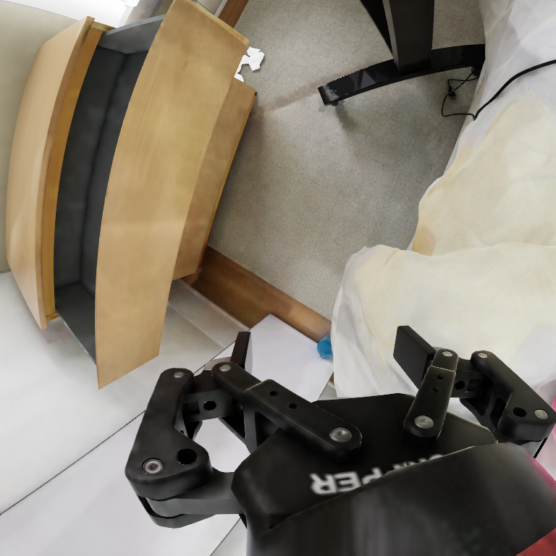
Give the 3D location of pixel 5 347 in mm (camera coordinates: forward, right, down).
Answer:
(549, -840, 215)

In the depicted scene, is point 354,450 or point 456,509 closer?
point 456,509

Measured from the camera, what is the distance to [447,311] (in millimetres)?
215

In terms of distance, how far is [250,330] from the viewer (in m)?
1.01

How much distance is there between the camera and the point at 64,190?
603 mm

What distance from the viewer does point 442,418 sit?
0.07 m

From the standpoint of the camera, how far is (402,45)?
470 mm

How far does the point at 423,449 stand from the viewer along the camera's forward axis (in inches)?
2.43

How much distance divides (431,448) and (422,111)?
39.02 inches

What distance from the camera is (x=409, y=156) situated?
0.78 m

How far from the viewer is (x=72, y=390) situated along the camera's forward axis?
23.31 inches

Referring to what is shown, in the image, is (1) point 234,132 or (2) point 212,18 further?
(1) point 234,132

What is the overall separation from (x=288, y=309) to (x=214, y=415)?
101.6 centimetres

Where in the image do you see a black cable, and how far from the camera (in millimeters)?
(450, 90), 645 millimeters

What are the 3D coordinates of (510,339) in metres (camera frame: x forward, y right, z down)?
(0.180, 0.202, 0.053)

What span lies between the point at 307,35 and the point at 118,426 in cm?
146.3

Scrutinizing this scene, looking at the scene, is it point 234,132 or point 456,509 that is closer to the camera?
point 456,509

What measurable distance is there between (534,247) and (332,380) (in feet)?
3.42
